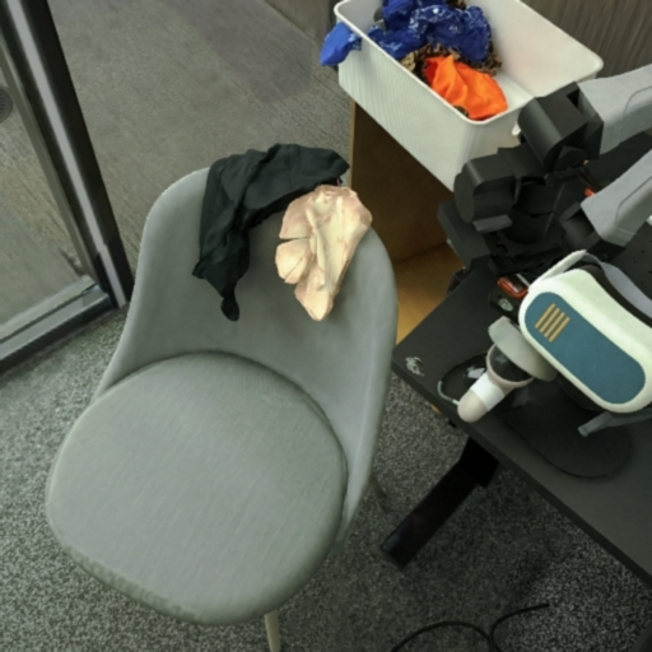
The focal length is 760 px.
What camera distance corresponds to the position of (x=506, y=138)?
3.991 ft

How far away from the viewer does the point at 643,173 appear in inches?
36.23

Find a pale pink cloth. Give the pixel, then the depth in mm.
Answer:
(343, 212), 1035 mm

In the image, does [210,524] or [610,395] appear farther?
[210,524]

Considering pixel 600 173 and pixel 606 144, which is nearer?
pixel 606 144

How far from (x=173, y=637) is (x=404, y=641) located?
465 millimetres

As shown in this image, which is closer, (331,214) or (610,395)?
(610,395)

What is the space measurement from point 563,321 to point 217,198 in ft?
1.827

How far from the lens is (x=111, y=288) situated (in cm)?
187.9

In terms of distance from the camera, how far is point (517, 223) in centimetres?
89.9

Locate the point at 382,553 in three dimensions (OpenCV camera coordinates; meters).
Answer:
(0.117, 0.471, 1.570)

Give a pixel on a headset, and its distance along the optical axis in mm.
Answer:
(605, 312), 742 mm

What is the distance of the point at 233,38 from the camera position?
100.77 inches

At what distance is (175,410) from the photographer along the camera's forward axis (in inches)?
49.64

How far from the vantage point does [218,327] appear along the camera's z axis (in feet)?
4.252

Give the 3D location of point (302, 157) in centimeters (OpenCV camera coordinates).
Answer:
(-3.3, -23.7, 106.4)

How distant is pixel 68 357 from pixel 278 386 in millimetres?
803

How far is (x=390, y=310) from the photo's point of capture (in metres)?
1.041

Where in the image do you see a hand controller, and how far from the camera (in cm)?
(476, 403), 87.0 cm

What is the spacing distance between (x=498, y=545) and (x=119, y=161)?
4.944 ft

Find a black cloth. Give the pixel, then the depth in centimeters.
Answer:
(246, 199), 106.1 centimeters
